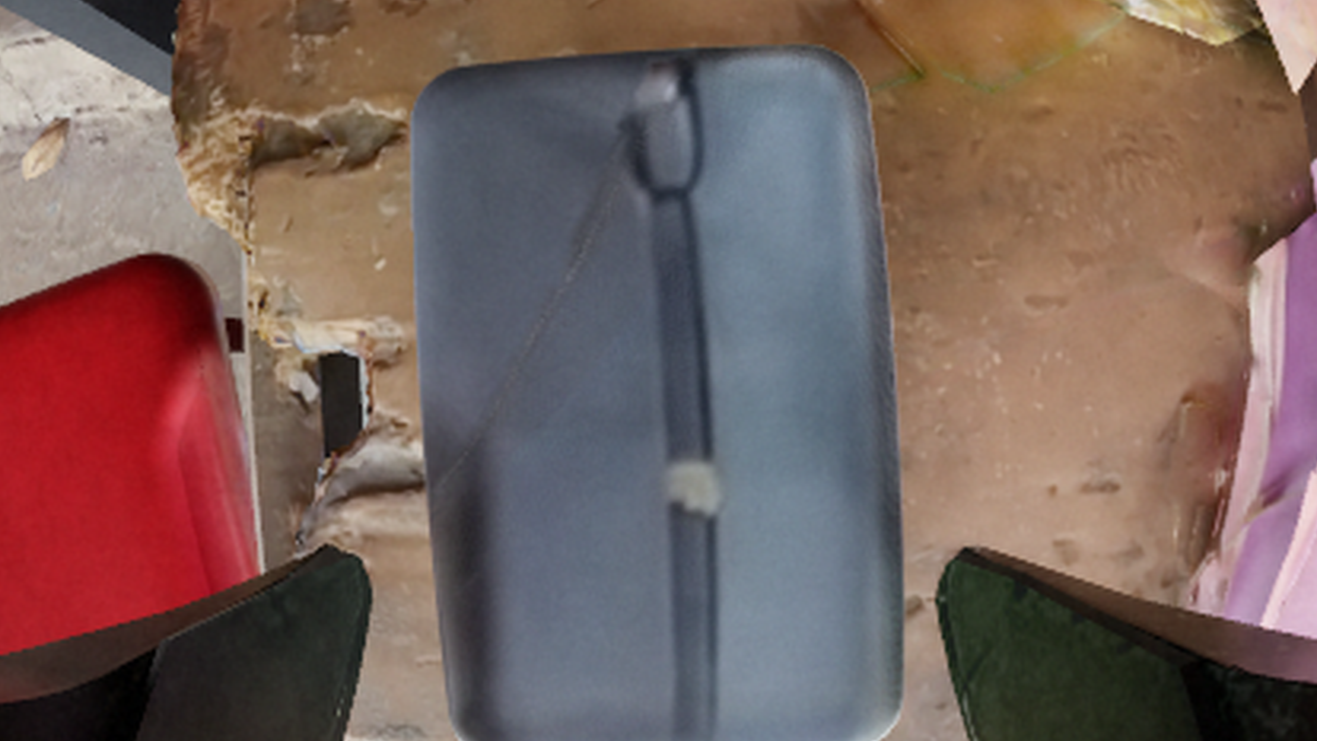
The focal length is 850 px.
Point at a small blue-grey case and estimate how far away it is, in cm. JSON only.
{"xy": [574, 450], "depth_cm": 12.4}
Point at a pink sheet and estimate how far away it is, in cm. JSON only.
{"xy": [1264, 332], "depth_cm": 21.7}
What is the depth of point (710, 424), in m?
0.123
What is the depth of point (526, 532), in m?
0.124
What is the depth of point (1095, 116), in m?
0.224
